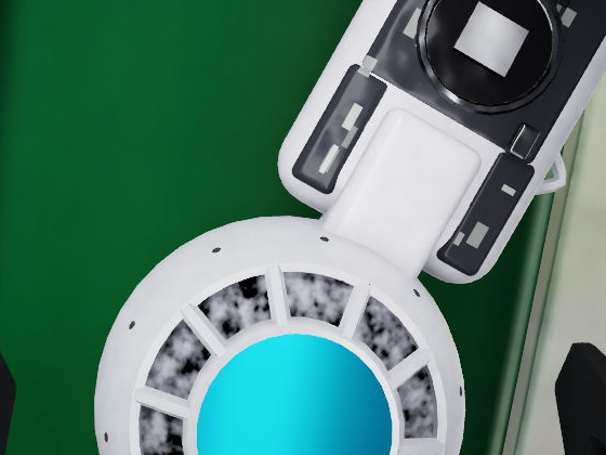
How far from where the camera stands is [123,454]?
0.101 m

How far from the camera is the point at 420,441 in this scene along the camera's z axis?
102 mm

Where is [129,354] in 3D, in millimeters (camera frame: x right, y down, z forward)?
(-27, 19, 104)

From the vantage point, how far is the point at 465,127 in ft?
0.384

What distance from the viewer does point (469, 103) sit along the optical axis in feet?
0.380

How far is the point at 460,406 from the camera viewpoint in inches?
4.37

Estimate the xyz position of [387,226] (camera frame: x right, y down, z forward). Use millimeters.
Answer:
(14, 0, 115)

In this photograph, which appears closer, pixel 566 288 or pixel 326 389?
pixel 326 389

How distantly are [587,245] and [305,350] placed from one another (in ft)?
0.468

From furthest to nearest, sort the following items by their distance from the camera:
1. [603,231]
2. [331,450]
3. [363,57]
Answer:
[603,231] > [363,57] > [331,450]

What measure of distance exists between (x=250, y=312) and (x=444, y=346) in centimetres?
3.2

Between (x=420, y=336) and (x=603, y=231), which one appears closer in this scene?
(x=420, y=336)

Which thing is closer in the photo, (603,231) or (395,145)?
(395,145)

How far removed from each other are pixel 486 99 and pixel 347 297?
0.042 m

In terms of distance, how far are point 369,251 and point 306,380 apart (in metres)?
0.027

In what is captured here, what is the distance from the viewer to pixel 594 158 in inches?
8.11

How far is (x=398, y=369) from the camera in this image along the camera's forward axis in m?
0.100

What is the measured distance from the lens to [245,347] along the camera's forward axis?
0.096m

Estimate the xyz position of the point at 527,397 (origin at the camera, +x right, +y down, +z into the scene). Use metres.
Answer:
(0.071, 0.053, 0.215)

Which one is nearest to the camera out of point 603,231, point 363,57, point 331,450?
point 331,450

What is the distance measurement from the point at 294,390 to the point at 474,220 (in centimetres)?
4.5

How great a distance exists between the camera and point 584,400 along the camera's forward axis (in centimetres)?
11.3

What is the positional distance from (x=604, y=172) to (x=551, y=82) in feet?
0.335
